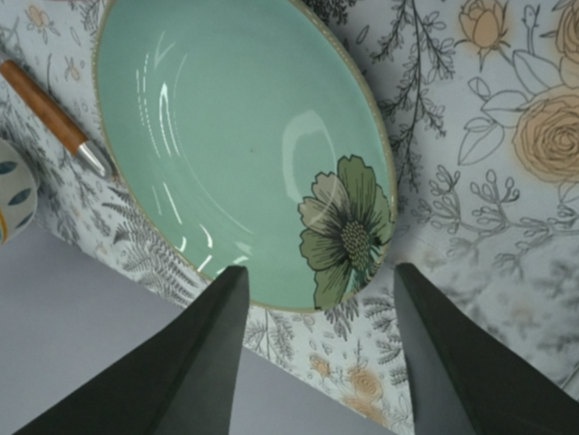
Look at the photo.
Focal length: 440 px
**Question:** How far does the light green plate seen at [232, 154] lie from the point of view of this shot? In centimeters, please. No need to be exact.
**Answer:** 27

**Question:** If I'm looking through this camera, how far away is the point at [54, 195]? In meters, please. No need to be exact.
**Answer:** 0.45

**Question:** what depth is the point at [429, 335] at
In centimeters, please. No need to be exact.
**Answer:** 8

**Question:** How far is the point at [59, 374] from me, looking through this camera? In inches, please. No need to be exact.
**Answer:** 17

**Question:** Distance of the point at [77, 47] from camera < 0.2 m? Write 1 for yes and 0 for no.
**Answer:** 0

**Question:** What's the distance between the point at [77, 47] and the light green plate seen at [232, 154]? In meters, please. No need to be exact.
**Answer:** 0.14

